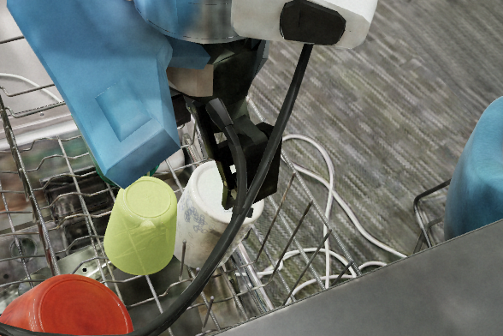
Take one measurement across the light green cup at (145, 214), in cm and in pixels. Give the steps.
True size ≈ 10.5 cm
Opposite edges: (131, 274), (155, 178)
Apparent size = √((155 − 131)² + (274 − 178)²) = 99 px
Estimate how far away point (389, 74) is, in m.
1.653
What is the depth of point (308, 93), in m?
1.575
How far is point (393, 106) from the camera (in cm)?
157.7
